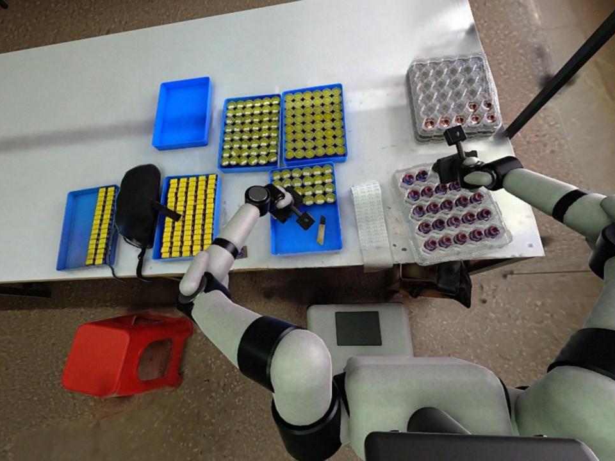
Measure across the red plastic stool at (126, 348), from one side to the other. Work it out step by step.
Physical size ≈ 39.6 cm
Opposite edges: (122, 315), (132, 394)
Apparent size = √((132 - 122)² + (394 - 315)²) = 80 px
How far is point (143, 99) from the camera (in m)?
1.27
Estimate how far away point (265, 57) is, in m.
1.23
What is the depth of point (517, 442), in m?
0.24
